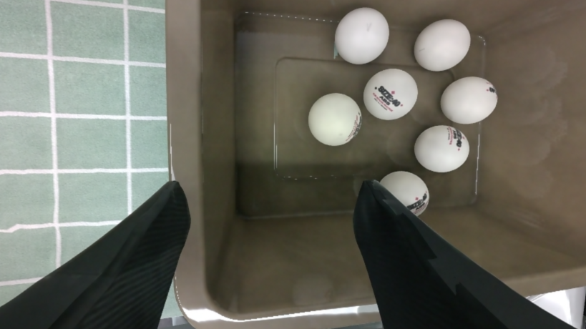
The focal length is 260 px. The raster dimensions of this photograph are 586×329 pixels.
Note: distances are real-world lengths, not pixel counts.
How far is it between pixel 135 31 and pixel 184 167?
135 mm

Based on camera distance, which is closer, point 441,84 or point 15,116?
point 15,116

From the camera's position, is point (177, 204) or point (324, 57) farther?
point (324, 57)

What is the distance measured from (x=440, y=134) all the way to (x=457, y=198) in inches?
3.56

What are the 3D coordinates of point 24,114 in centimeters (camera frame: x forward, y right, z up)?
(17.0, -18.5, 3.5)

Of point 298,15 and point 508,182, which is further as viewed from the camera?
point 508,182

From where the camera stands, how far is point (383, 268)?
0.081 metres

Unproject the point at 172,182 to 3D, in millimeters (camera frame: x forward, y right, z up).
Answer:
(88, -41, -6)

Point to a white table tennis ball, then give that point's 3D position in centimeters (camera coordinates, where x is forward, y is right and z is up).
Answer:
[361,29], at (18.6, 4.8, 9.6)

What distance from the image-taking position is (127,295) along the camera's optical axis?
6.0 cm

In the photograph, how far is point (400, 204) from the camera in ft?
0.266

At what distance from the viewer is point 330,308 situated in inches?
5.73

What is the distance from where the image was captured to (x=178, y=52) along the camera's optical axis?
11.0 centimetres

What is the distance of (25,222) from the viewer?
17.8 centimetres

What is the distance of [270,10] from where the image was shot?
0.200 meters

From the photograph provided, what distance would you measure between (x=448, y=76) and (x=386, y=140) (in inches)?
3.46

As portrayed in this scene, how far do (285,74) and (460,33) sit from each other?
0.451 feet

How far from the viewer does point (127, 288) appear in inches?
2.37
